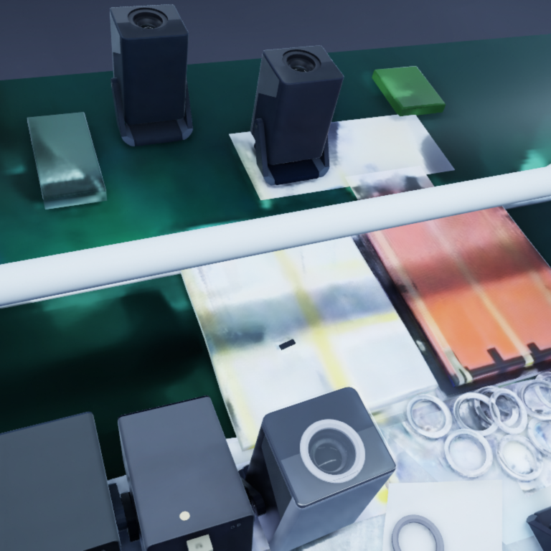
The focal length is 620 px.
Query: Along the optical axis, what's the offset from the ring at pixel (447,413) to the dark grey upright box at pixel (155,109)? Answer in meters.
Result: About 0.29 m.
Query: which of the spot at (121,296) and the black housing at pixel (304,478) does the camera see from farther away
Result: The spot at (121,296).
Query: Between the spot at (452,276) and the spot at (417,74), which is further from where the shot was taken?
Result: The spot at (417,74).
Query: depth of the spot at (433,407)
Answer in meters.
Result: About 1.17 m.
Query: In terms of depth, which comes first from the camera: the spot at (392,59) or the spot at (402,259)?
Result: The spot at (402,259).
